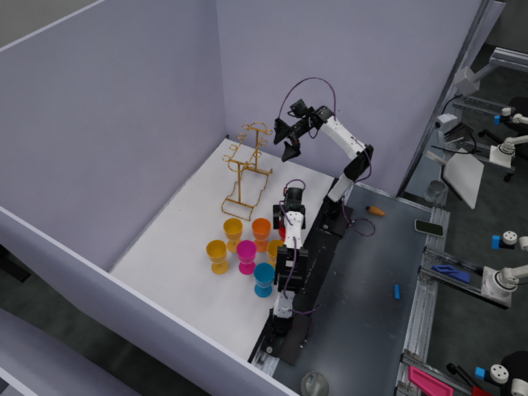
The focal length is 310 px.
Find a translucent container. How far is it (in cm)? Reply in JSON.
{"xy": [309, 386], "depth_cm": 105.1}
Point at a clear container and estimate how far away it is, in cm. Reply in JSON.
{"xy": [436, 189], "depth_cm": 165.3}
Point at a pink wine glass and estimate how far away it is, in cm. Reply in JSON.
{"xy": [246, 249], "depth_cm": 133.4}
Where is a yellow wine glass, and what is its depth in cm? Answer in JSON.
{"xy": [216, 254], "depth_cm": 134.0}
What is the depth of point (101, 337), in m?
1.907
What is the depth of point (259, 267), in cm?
124.7
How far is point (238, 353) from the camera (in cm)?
117.6
